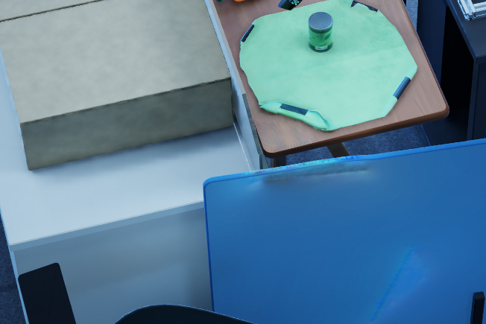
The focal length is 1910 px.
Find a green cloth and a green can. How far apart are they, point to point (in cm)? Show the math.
Green cloth: at (270, 47), depth: about 345.1 cm
Green can: at (320, 24), depth: about 340.2 cm
Offset in the image plane: about 9.7 cm
Depth offset = 345.1 - 340.2 = 4.9 cm
Total distance = sqrt(offset in the image plane^2 + depth offset^2) = sqrt(9.7^2 + 4.9^2) = 10.9 cm
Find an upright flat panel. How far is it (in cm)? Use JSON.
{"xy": [247, 131], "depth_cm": 337.6}
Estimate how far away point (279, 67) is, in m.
3.420
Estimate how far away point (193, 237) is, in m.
3.464
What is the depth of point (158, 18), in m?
3.469
